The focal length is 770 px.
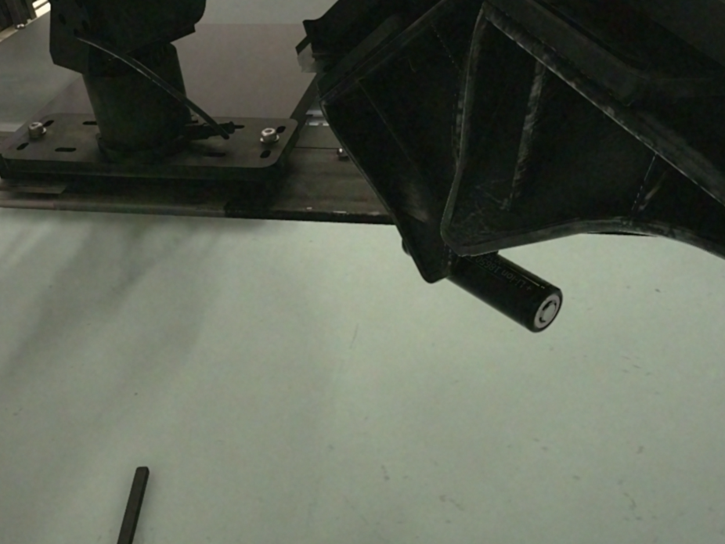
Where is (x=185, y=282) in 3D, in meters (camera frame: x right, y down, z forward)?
(-0.103, 0.006, 0.448)

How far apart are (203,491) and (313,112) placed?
13.45 inches

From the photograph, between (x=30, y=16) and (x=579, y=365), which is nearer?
(x=579, y=365)

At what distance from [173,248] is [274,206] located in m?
0.070

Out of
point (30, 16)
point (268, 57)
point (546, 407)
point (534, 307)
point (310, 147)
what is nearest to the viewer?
point (534, 307)

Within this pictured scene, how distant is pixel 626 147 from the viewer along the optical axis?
0.185 m

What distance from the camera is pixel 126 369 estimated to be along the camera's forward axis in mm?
394

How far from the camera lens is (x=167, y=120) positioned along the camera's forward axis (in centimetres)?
50.2

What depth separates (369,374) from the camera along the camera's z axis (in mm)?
377

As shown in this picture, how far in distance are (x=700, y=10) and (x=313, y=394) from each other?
255 millimetres

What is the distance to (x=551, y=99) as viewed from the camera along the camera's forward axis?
19.2 centimetres

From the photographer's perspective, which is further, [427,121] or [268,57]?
[268,57]

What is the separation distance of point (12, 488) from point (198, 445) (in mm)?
82

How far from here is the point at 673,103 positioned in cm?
17.4

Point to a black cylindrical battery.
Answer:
(488, 278)

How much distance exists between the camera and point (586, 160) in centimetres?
19.5

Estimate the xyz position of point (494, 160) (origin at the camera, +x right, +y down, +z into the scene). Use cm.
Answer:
(3.8, -3.2, 22.2)

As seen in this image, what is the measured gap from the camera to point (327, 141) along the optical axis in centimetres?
56.4

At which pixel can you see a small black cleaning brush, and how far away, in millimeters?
[130,531], 313 millimeters
